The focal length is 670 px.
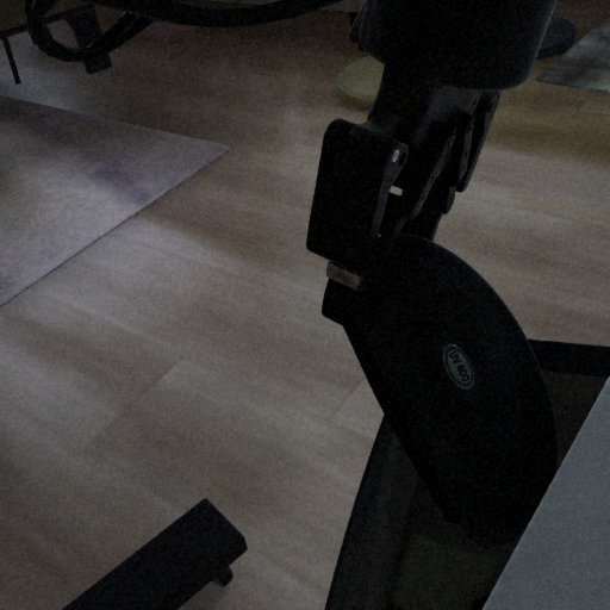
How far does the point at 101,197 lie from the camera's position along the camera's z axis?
65.52 inches

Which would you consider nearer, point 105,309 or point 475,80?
point 475,80

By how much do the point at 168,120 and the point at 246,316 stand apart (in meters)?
0.99

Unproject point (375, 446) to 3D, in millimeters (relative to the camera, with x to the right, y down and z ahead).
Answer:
(37, 73, 347)

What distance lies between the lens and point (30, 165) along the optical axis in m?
1.86

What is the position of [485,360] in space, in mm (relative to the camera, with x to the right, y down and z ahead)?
(87, 27, 321)

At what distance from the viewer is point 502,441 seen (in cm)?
31.7

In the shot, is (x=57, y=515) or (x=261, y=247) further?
(x=261, y=247)

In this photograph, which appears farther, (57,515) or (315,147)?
(315,147)

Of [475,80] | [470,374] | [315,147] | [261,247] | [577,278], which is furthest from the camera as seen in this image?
[315,147]

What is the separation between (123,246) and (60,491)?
0.65 metres

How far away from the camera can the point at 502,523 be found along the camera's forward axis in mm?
315

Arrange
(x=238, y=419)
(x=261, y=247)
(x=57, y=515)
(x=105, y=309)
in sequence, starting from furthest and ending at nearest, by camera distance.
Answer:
(x=261, y=247), (x=105, y=309), (x=238, y=419), (x=57, y=515)

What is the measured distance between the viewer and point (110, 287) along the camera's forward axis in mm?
1368

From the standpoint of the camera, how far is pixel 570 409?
41.6 cm

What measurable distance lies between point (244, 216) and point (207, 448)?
0.66 meters

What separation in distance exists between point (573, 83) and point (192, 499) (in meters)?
1.56

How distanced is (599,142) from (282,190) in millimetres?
767

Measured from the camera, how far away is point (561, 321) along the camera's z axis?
1139mm

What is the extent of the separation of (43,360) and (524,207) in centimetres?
101.2

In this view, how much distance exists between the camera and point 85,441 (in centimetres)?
105.2

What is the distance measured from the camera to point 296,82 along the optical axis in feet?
6.95

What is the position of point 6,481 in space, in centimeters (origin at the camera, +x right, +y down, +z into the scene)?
(-45.0, 26.7, 100.8)
